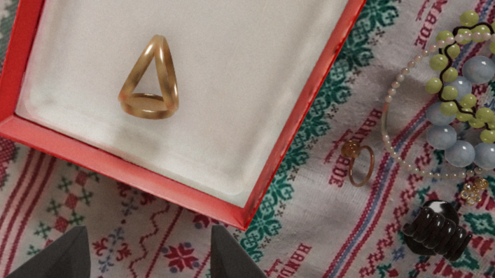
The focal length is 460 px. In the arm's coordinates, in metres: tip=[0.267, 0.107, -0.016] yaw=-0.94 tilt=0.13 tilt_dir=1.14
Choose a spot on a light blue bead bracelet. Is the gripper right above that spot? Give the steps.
Light blue bead bracelet: pixel (494, 155)
Going straight down, the gripper lands at: (172, 148)
Gap right in the picture ≈ 0.132 m
Gap up in the picture ≈ -0.009 m
Picture right, in the arm's axes = (cos(yaw), sin(yaw)) = (cos(-0.94), sin(-0.94)) = (0.590, -0.808)
Picture up, in the arm's axes = (-sin(yaw), cos(yaw)) = (0.808, 0.590)
Move = gap right × picture right + gap up × picture up = 0.132 × (0.590, -0.808) + (-0.009) × (0.808, 0.590) = (0.071, -0.112) m
New position = tip + move = (0.267, 0.107) + (0.071, -0.112) = (0.338, -0.005) m
Distance to move = √(0.071² + (-0.112)²) = 0.133 m
Lined up (within 0.02 m)? 0.133 ≥ 0.02, so no
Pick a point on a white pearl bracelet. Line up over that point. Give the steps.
White pearl bracelet: pixel (451, 40)
Going straight down, the gripper lands at: (172, 148)
Gap right in the picture ≈ 0.106 m
Gap up in the picture ≈ 0.039 m
Picture right, in the arm's axes = (cos(yaw), sin(yaw)) = (cos(-0.94), sin(-0.94)) = (0.590, -0.808)
Picture up, in the arm's axes = (-sin(yaw), cos(yaw)) = (0.808, 0.590)
Move = gap right × picture right + gap up × picture up = 0.106 × (0.590, -0.808) + 0.039 × (0.808, 0.590) = (0.094, -0.063) m
New position = tip + move = (0.267, 0.107) + (0.094, -0.063) = (0.361, 0.044) m
Distance to move = √(0.094² + (-0.063)²) = 0.113 m
Lined up before moving (within 0.02 m)? 0.113 ≥ 0.02, so no
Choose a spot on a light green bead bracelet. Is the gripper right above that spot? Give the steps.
Light green bead bracelet: pixel (433, 86)
Going straight down, the gripper lands at: (172, 148)
Gap right in the picture ≈ 0.104 m
Gap up in the picture ≈ 0.020 m
Picture right, in the arm's axes = (cos(yaw), sin(yaw)) = (cos(-0.94), sin(-0.94)) = (0.590, -0.808)
Picture up, in the arm's axes = (-sin(yaw), cos(yaw)) = (0.808, 0.590)
Move = gap right × picture right + gap up × picture up = 0.104 × (0.590, -0.808) + 0.020 × (0.808, 0.590) = (0.078, -0.072) m
New position = tip + move = (0.267, 0.107) + (0.078, -0.072) = (0.345, 0.035) m
Distance to move = √(0.078² + (-0.072)²) = 0.106 m
Lined up (within 0.02 m)? 0.106 ≥ 0.02, so no
